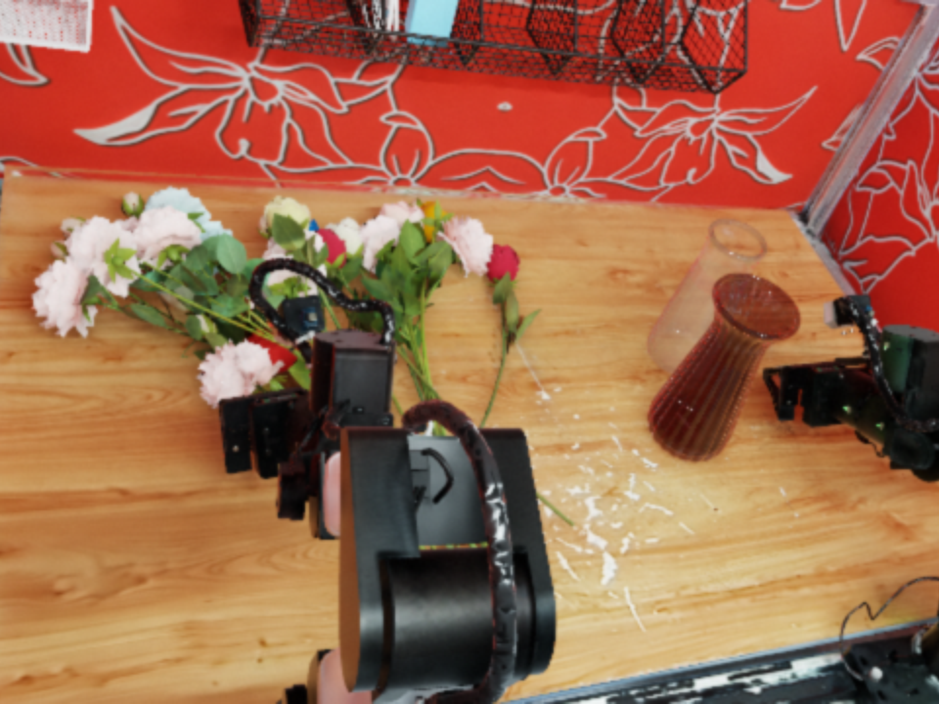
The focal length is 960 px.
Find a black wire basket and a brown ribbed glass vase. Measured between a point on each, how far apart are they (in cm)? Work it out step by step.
Black wire basket: pixel (253, 22), depth ≈ 92.7 cm
Brown ribbed glass vase: pixel (726, 372), depth ≈ 101.6 cm
Gap in the image plane ≈ 57.9 cm
Depth gap = 101.6 - 92.7 = 8.9 cm
Total distance = √(gap in the image plane² + depth gap²) = √(57.9² + 8.9²) = 58.6 cm
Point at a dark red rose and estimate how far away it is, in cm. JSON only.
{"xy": [503, 286], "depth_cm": 120.1}
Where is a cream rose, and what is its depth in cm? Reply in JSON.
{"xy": [282, 214], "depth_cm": 106.9}
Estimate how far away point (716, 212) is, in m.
1.498
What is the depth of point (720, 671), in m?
0.968
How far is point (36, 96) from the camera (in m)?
1.076
